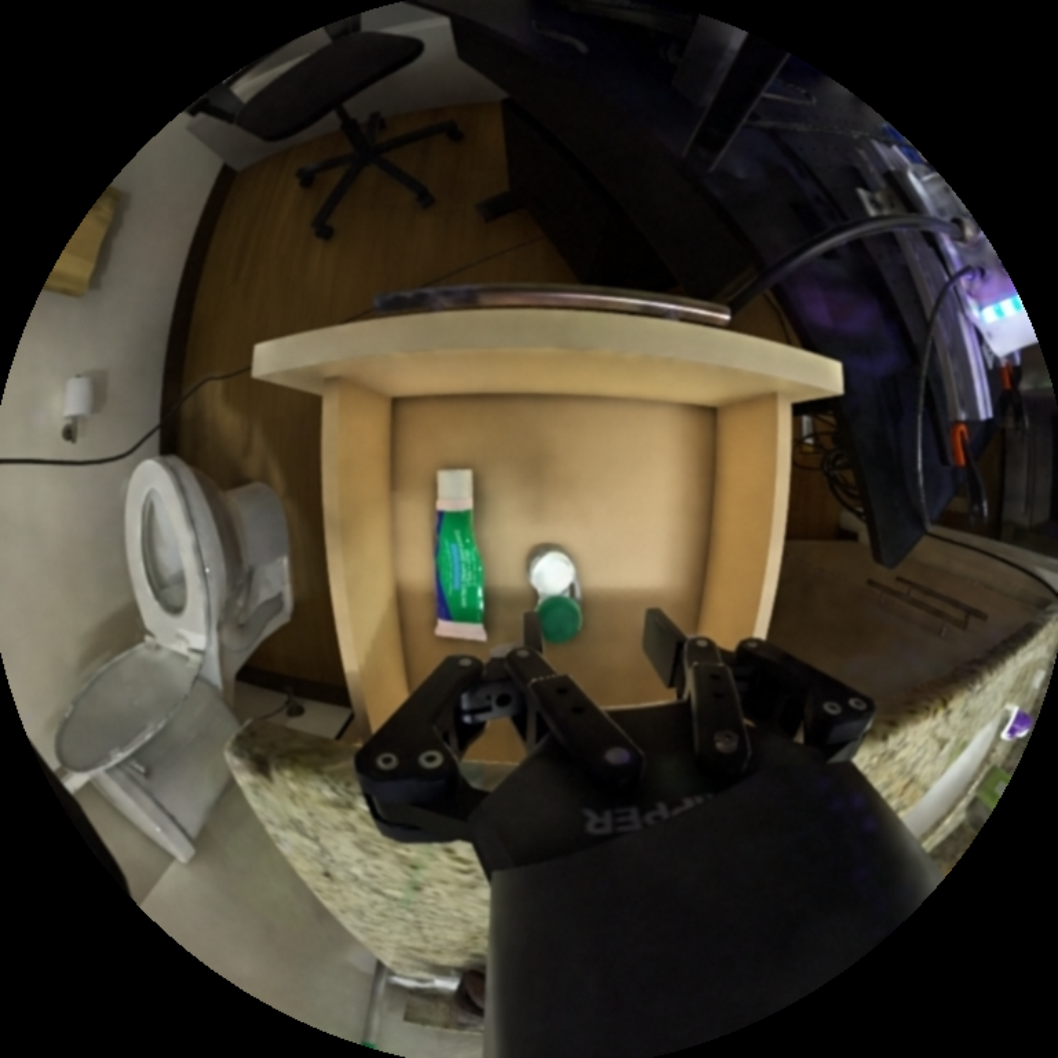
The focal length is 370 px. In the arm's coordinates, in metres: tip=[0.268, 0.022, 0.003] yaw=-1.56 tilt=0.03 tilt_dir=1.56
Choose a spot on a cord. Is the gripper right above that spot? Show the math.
Cord: at (918, 431)
Spot straight below the gripper: (573, 572)
Gap right in the picture ≈ 0.277 m
Gap up in the picture ≈ 0.119 m
Picture right, in the arm's axes = (cos(yaw), sin(yaw)) = (cos(-1.56), sin(-1.56)) = (0.011, -1.000)
Picture up, in the arm's axes = (-sin(yaw), cos(yaw)) = (1.000, 0.011)
Move = gap right × picture right + gap up × picture up = 0.277 × (0.011, -1.000) + 0.119 × (1.000, 0.011) = (0.122, -0.276) m
Target = tip + move = (0.268, 0.022) + (0.122, -0.276) = (0.390, -0.254) m
Distance to move = √(0.122² + (-0.276)²) = 0.302 m
Lined up (within 0.02 m)? 0.302 ≥ 0.02, so no
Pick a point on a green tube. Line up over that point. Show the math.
Green tube: at (455, 568)
Spot straight below the gripper: (573, 572)
Gap right in the picture ≈ -0.078 m
Gap up in the picture ≈ 0.005 m
Picture right, in the arm's axes = (cos(yaw), sin(yaw)) = (cos(-1.56), sin(-1.56)) = (0.011, -1.000)
Picture up, in the arm's axes = (-sin(yaw), cos(yaw)) = (1.000, 0.011)
Move = gap right × picture right + gap up × picture up = -0.078 × (0.011, -1.000) + 0.005 × (1.000, 0.011) = (0.004, 0.078) m
Target = tip + move = (0.268, 0.022) + (0.004, 0.078) = (0.272, 0.100) m
Distance to move = √(0.004² + 0.078²) = 0.078 m
Lined up to begin with (within 0.02 m)? 0.078 ≥ 0.02, so no
